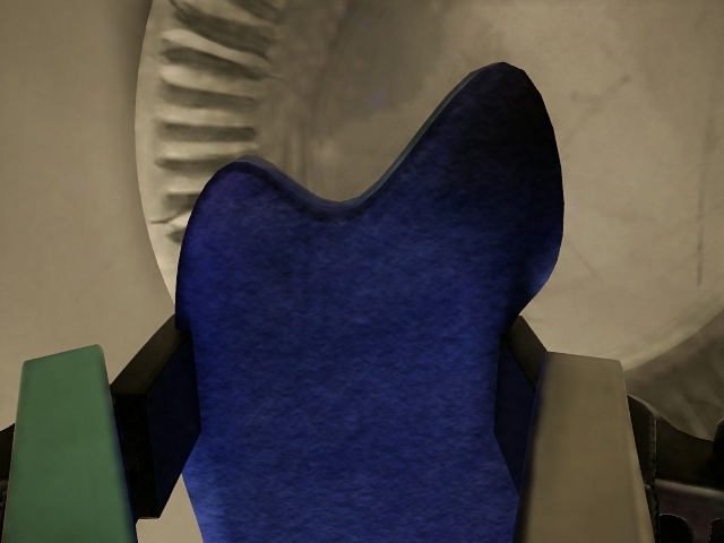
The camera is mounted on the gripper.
(1) Could you estimate how far the spot at pixel <24, 385> is from the camera? I need it in cm.
Solution: 7.2
(2) Can you measure the spot at pixel <395, 381> to the spot at pixel <475, 109>? I need it in cm.
Solution: 5.3
(3) Now determine: the spot at pixel <518, 220> or the spot at pixel <674, 209>, which is farther from the camera?
Solution: spot at pixel <674, 209>
(4) What is the Euclidean distance between the spot at pixel <674, 209> and the spot at pixel <24, 385>? I need it in cm.
Solution: 16.7
